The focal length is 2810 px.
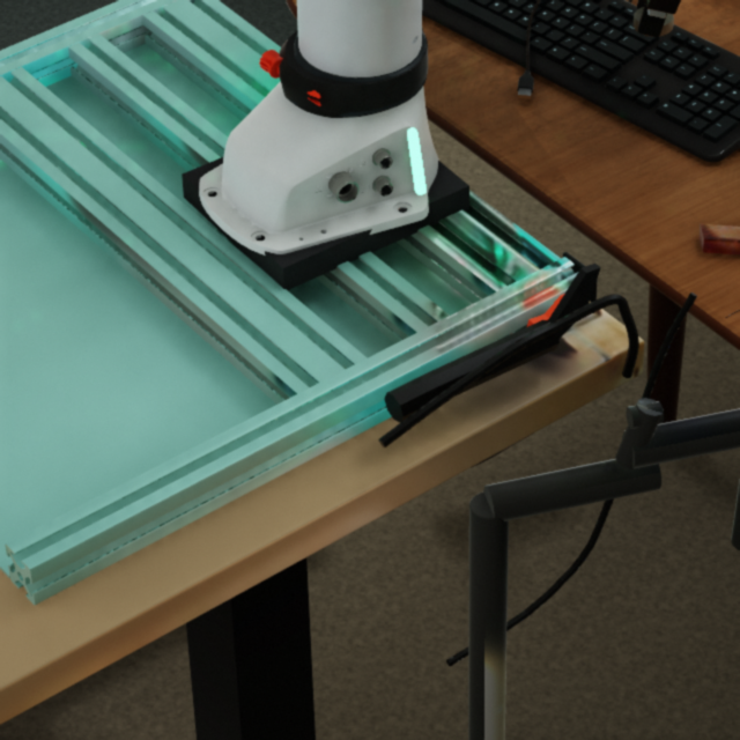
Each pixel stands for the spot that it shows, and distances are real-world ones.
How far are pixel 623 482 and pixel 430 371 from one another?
41.8cm

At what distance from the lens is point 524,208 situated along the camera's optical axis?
3.825m

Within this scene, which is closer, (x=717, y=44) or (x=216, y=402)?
(x=216, y=402)

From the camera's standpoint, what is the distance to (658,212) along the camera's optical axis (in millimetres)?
2592

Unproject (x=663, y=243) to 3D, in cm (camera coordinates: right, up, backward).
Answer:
(26.7, 11.5, -255.7)

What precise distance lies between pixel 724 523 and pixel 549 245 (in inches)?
22.31

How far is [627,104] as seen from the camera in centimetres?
270.2

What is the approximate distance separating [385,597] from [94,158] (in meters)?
0.831

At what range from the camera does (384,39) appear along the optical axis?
2.437m

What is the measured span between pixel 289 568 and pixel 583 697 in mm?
814

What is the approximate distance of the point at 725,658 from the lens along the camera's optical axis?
10.466 ft

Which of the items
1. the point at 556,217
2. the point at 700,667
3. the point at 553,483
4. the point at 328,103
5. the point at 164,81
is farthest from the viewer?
the point at 556,217

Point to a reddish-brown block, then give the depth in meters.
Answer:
[709,239], 2.535 meters

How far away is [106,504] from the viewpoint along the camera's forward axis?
228.2 centimetres

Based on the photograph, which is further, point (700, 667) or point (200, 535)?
point (700, 667)

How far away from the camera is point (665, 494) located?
3.395 meters

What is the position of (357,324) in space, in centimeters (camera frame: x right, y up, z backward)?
(-1.1, 4.1, -250.5)

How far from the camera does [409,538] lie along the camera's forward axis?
3.347 meters
